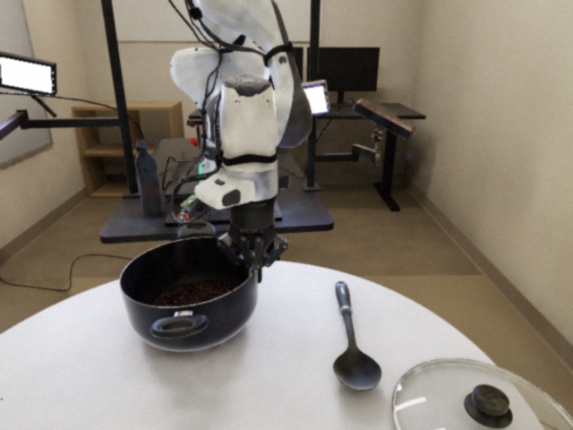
Q: please estimate depth for the dark bottle at x=142, y=164
(in cm) Roughly is fine. Reply in plain English.
A: The camera is separated from the dark bottle at x=142, y=164 by 107 centimetres.
Q: Is it the black spoon at x=346, y=371 or the black pot at x=149, y=285 that's farther from the camera? Reply in plain English.
A: Between the black pot at x=149, y=285 and the black spoon at x=346, y=371, the one that lies farther from the camera is the black pot.
Q: How far back from the lens is pixel x=106, y=227, in cm? Roughly is fine. Reply in plain English.
A: Pixel x=106, y=227 appears at a camera distance of 106 centimetres.
Q: how far away is pixel x=257, y=391 from the camera in this shot
(in cm) Roughly is fine. Reply in plain English.
A: From the lens, pixel x=257, y=391 is about 63 centimetres away.
Q: I need to know which of pixel x=287, y=324 and pixel x=570, y=77 is farther from the camera. Reply in plain English.
A: Between pixel x=570, y=77 and pixel x=287, y=324, the one that lies farther from the camera is pixel x=570, y=77.
